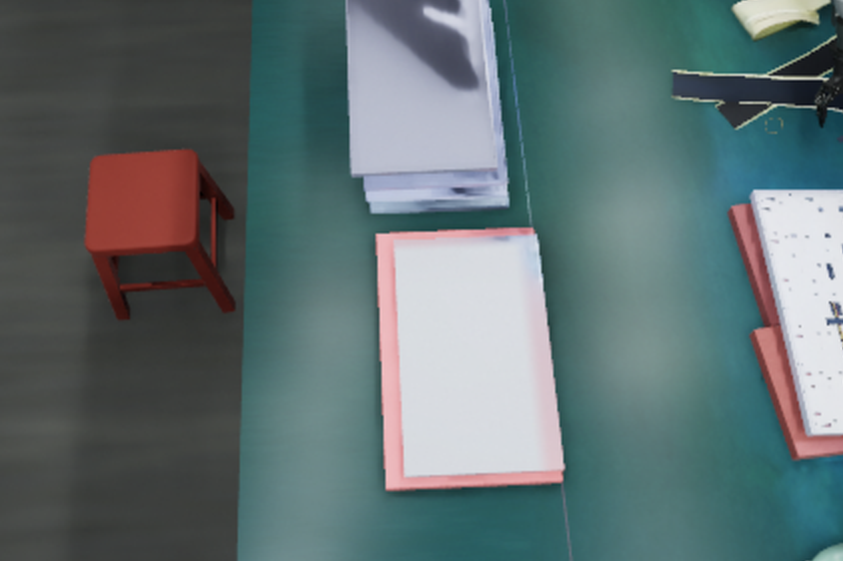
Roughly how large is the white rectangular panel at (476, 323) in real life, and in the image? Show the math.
Actual size ≈ 54.2 cm
Edges: (473, 237), (483, 474)
Size in pixels = sqrt((483 - 473)^2 + (474 - 237)^2) = 237 px
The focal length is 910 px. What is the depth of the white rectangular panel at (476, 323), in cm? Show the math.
Depth = focal length * actual size / size in pixels = 910 * 54.2 / 237 = 208.1 cm
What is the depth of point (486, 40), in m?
2.25
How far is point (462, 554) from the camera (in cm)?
185.8
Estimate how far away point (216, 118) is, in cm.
319.2
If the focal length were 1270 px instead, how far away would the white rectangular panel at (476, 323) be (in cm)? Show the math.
Depth = focal length * actual size / size in pixels = 1270 * 54.2 / 237 = 290.4 cm
